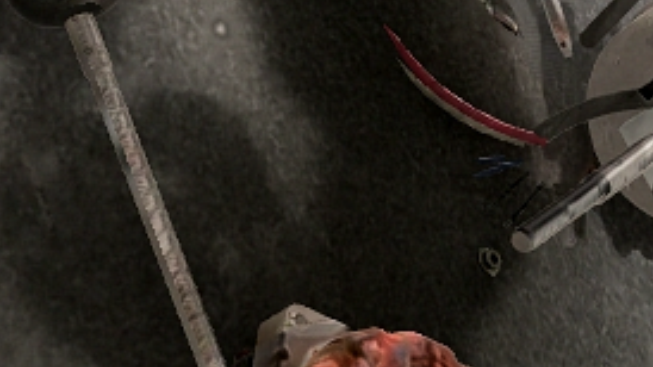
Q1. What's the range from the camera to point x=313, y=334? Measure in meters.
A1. Approximately 0.378 meters.

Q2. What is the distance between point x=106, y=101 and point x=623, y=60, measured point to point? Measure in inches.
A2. Approximately 7.8 inches.

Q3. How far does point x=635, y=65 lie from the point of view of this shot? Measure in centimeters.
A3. Approximately 48.9 centimeters.

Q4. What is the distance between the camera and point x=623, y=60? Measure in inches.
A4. Approximately 19.3 inches.

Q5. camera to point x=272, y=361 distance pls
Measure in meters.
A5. Approximately 0.371 meters.

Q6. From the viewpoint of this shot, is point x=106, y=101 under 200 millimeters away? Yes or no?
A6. No.

